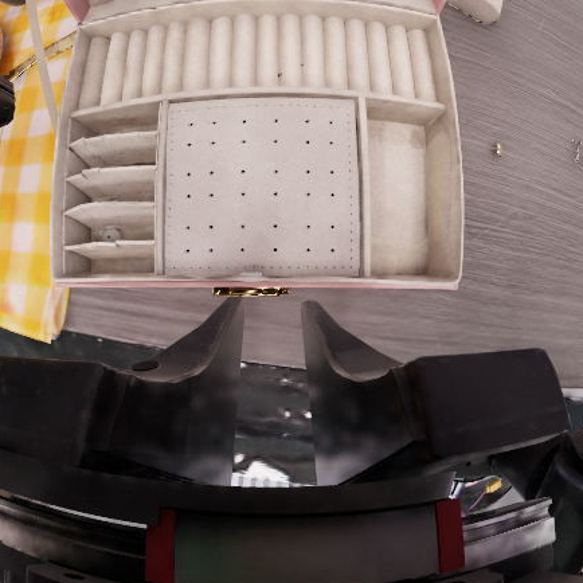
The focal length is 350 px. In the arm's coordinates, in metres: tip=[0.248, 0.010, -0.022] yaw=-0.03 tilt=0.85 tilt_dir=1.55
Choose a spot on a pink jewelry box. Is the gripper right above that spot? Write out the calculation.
Pink jewelry box: pixel (329, 23)
Where the gripper would land: (272, 287)
Error right in the image: about 0.036 m
Error up in the image: about 0.160 m
Image right, in the arm's axes = (cos(yaw), sin(yaw)) = (cos(-0.03), sin(-0.03)) = (1.000, -0.030)
Image up, in the arm's axes = (-sin(yaw), cos(yaw)) = (0.030, 1.000)
Move = error right * image right + error up * image up = 0.036 * (1.000, -0.030) + 0.160 * (0.030, 1.000) = (0.041, 0.159) m
Target = tip + move = (0.248, 0.010) + (0.041, 0.159) = (0.289, 0.169) m
Distance to move = sqrt(0.041^2 + 0.159^2) = 0.164 m
Lined up (within 0.02 m)? 0.164 >= 0.02, so no
